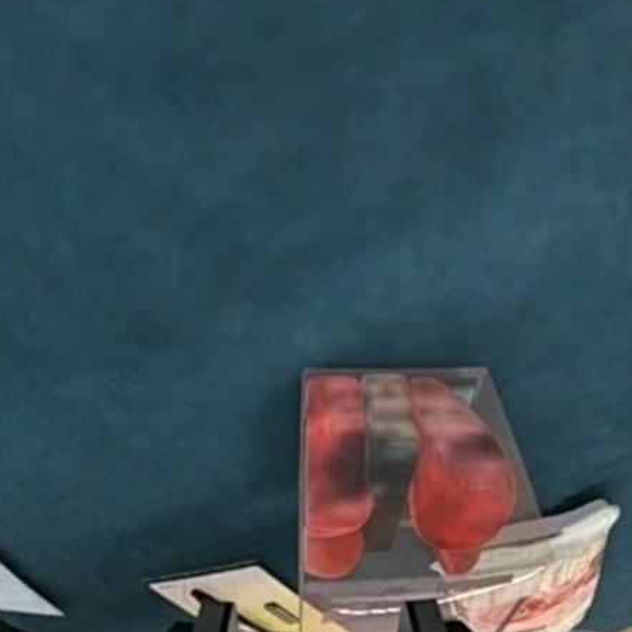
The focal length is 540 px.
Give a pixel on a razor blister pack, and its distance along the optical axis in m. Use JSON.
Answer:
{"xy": [254, 597], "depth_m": 0.357}

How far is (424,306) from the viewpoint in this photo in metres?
0.213

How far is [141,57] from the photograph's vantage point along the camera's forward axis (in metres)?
0.153

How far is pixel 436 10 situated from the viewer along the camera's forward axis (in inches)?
5.77

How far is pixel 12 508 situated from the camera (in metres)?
0.305

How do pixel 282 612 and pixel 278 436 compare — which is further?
pixel 282 612

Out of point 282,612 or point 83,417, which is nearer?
point 83,417

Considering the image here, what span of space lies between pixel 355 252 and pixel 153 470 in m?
0.166

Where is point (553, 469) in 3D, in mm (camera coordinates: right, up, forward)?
(137, -90, 283)

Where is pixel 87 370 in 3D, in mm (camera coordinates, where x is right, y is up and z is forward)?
(-104, -26, 231)

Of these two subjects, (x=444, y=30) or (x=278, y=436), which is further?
(x=278, y=436)

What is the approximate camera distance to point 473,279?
20.6 cm

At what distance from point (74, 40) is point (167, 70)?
0.112 ft

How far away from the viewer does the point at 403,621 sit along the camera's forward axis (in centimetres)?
10.0

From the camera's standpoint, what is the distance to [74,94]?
15.9cm

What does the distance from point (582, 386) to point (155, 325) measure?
8.00 inches

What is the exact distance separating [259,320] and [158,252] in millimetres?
49

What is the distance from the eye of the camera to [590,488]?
30.0 centimetres
